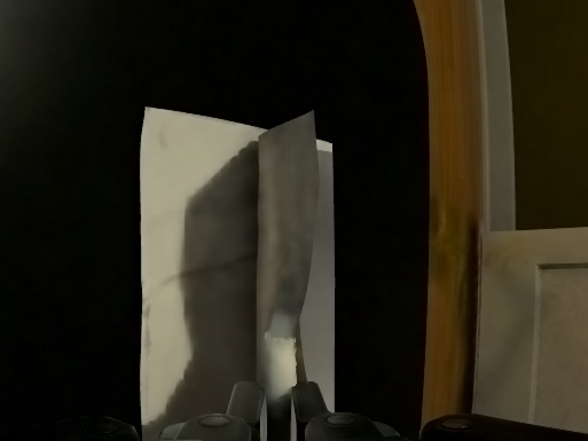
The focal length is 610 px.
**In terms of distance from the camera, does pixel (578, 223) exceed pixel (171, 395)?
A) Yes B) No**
A) Yes

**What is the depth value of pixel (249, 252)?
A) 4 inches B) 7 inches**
B) 7 inches

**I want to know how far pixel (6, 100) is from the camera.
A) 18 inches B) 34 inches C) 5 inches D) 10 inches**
C) 5 inches

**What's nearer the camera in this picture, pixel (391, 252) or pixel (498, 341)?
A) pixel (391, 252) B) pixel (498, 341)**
A) pixel (391, 252)

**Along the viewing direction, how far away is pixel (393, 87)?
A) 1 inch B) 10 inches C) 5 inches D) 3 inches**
B) 10 inches

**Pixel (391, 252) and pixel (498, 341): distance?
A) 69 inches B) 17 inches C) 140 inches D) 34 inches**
A) 69 inches

